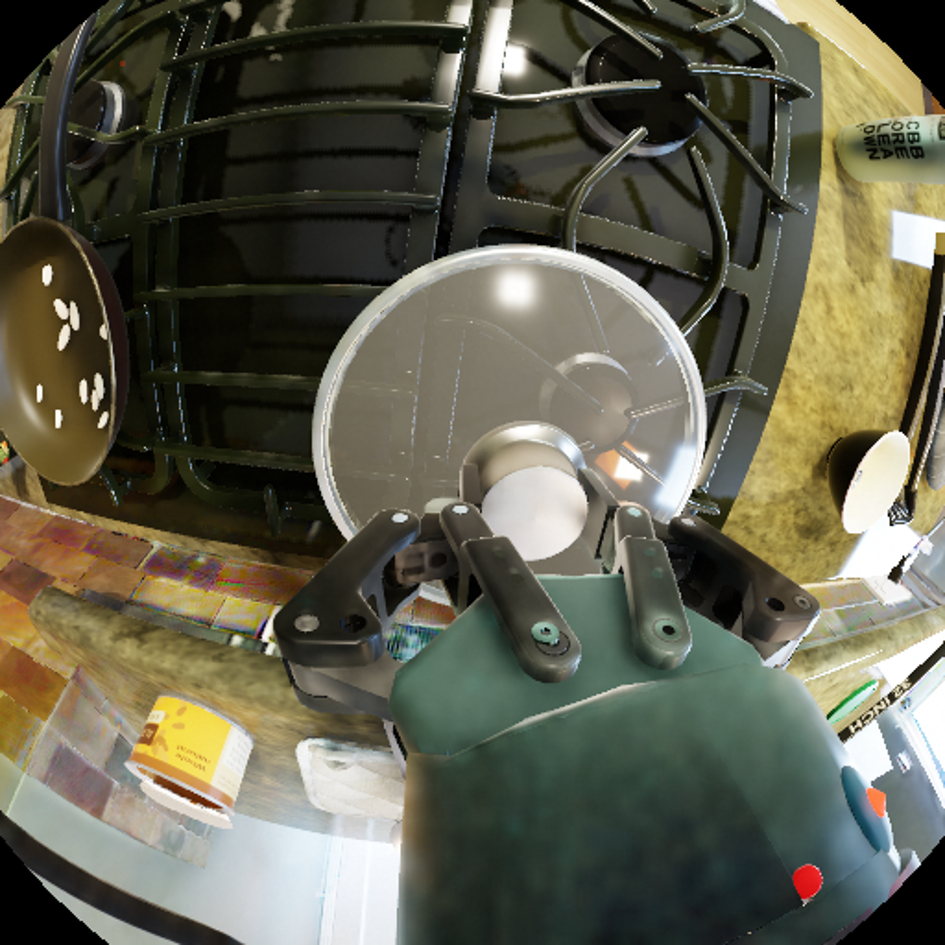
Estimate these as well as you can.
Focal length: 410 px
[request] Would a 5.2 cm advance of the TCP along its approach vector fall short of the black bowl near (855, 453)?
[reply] yes
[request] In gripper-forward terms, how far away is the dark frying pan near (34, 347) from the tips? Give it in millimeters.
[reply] 68 mm.
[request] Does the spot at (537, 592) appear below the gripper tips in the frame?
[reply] Yes.
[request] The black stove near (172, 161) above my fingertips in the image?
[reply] Yes.
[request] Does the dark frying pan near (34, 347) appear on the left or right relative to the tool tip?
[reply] Hmm, left.
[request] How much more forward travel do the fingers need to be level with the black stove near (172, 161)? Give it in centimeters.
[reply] About 8.6 cm.
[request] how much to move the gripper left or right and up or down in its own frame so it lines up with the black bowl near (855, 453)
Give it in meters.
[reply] Go 0.336 m right and 0.015 m down.
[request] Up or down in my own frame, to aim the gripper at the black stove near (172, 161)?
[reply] Go up.
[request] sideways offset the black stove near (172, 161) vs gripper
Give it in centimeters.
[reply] 22.0 cm left, approximately.
